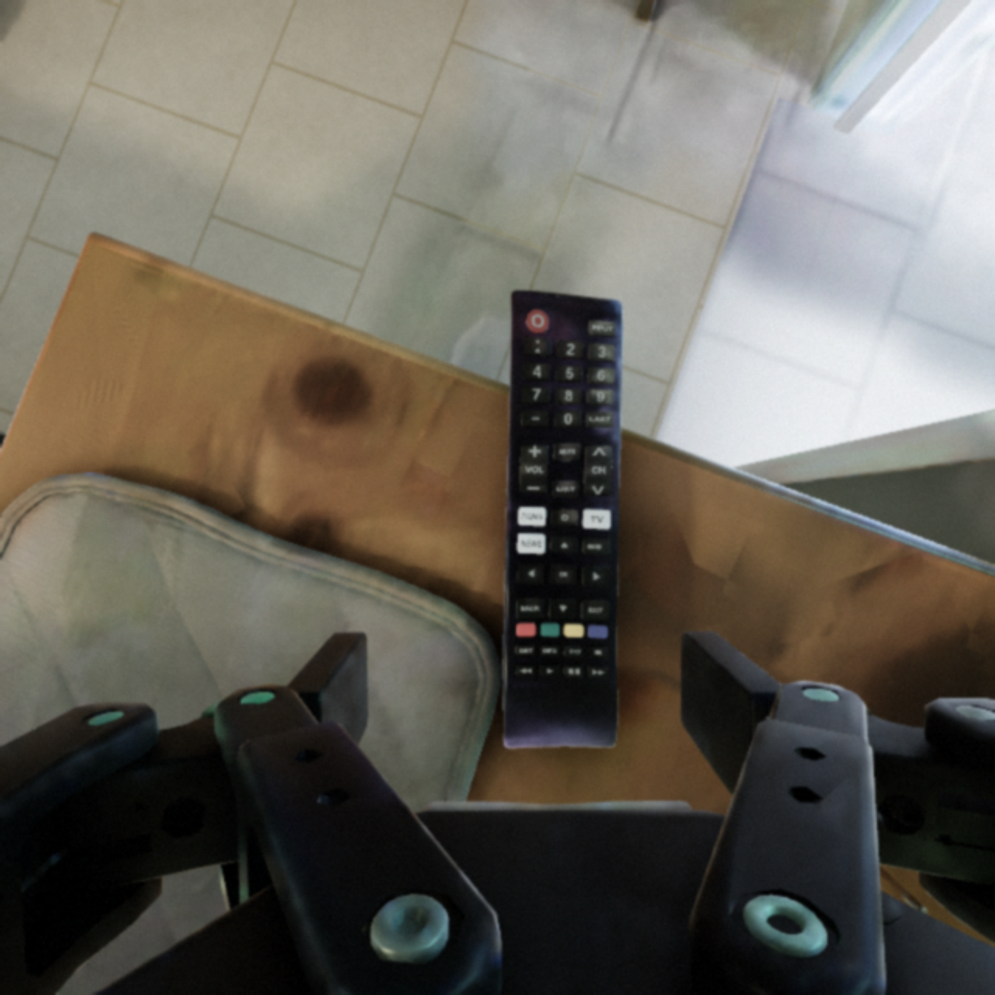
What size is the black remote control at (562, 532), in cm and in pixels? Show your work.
Actual span: about 17.1 cm
Edge pixels: (560, 746), (565, 294)
Apparent span = sqrt((565 - 560)^2 + (746 - 294)^2) = 452 px
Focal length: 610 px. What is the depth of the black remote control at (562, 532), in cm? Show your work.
Distance = focal length * actual span / apparent span = 610 * 17.1 / 452 = 23.1 cm
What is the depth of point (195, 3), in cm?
116.7
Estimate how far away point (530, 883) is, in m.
0.054
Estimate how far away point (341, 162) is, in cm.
115.8
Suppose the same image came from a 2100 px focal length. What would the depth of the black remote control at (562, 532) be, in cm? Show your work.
Distance = focal length * actual span / apparent span = 2100 * 17.1 / 452 = 79.4 cm
